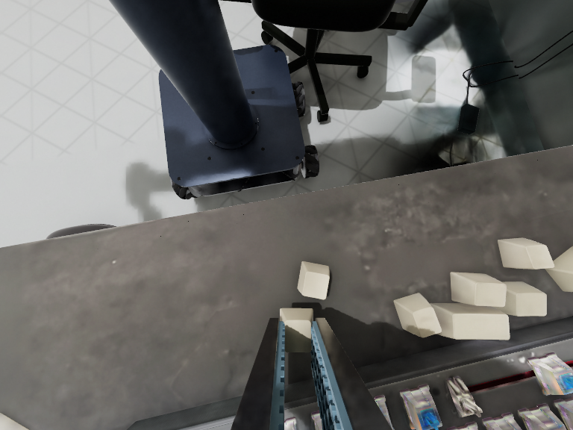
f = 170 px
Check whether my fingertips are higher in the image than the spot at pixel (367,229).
No.
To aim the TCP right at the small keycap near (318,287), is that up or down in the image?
It's up.
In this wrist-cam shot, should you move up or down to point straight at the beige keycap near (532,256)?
It's up.
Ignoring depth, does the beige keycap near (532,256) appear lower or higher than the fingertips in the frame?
The beige keycap near (532,256) is higher in the frame.
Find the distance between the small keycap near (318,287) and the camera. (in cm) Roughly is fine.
Looks like 10 cm.
